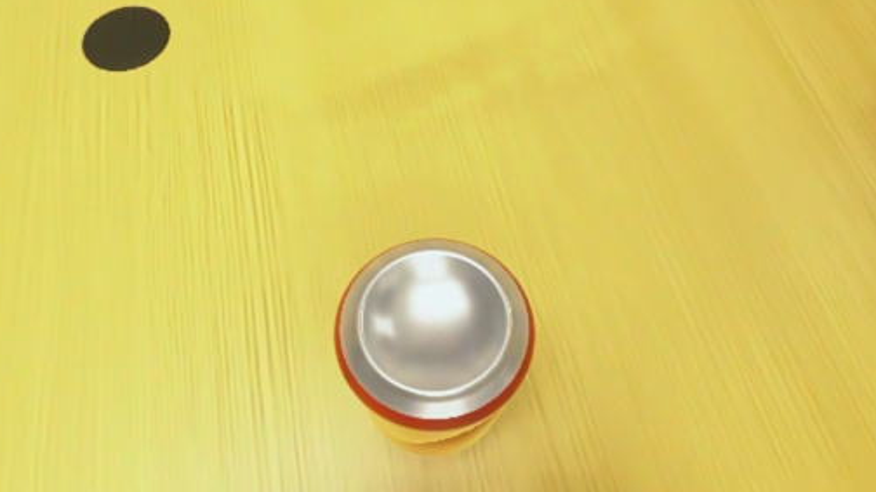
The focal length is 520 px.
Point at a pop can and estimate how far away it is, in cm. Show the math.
Pixel: (454, 364)
Opposite edges: (361, 267), (504, 410)
Apparent size = sqrt((504 - 361)^2 + (410 - 267)^2) = 202 px
True size ≈ 6.4 cm
Depth = focal length * true size / apparent size = 520 * 6.4 / 202 = 16.5 cm
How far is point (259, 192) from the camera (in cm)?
31.0
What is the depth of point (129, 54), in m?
0.35
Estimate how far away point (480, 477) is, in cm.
25.1
